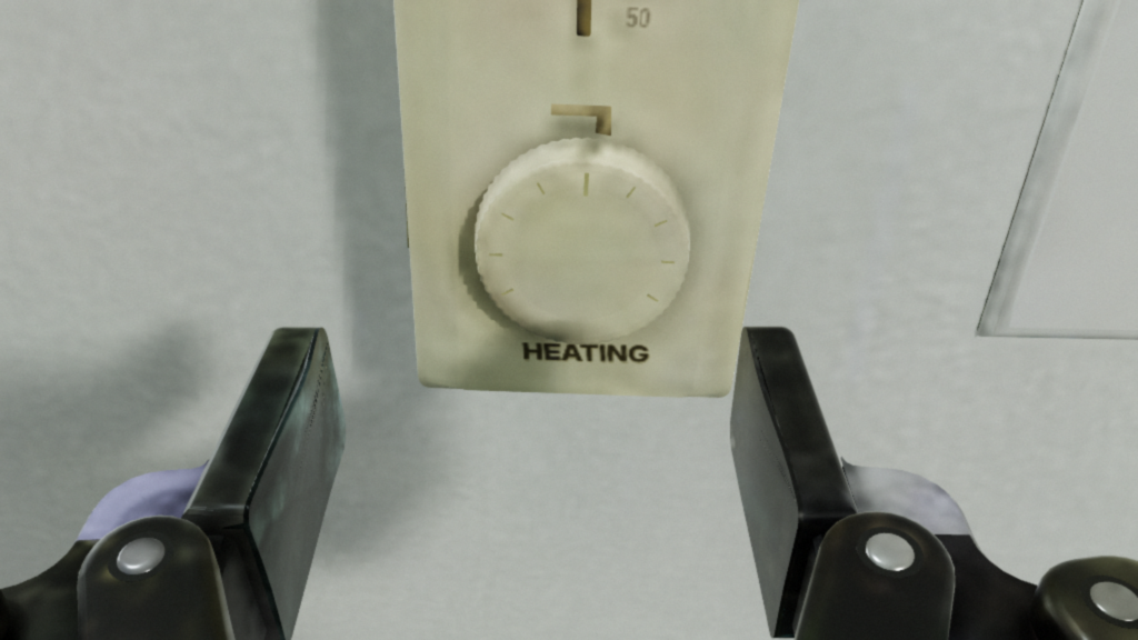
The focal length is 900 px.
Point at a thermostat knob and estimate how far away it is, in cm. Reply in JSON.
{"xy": [569, 231], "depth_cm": 16.5}
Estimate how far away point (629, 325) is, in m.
0.176
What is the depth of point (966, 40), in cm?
19.3
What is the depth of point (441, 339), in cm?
18.9
